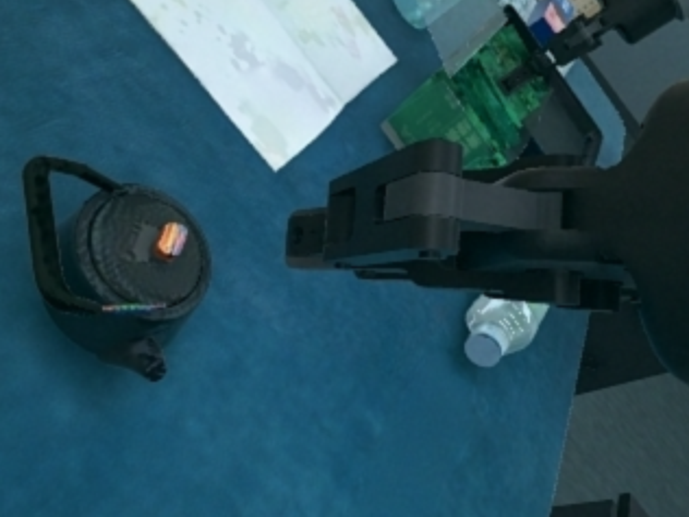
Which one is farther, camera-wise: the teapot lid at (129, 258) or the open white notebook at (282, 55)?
The open white notebook.
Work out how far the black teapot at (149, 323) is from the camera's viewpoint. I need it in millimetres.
Around 307 mm.
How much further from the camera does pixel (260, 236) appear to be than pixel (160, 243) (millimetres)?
Around 145 mm.
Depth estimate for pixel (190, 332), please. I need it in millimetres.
Around 382 mm.
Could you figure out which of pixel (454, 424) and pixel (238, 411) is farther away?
Pixel (454, 424).
